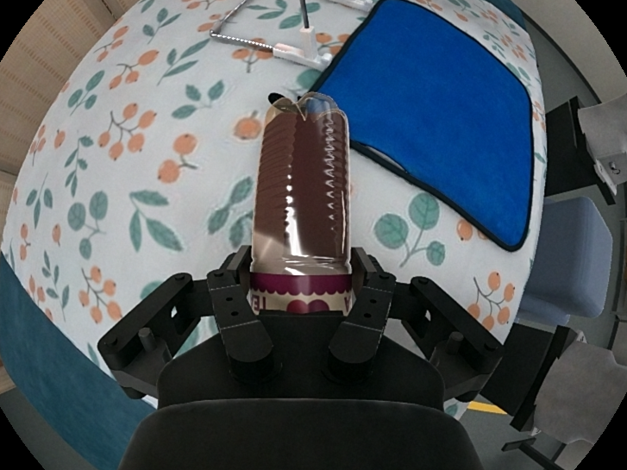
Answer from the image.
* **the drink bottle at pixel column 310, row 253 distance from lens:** 12.2 centimeters
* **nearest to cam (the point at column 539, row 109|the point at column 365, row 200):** the point at column 365, row 200
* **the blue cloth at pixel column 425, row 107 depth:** 21.2 centimeters
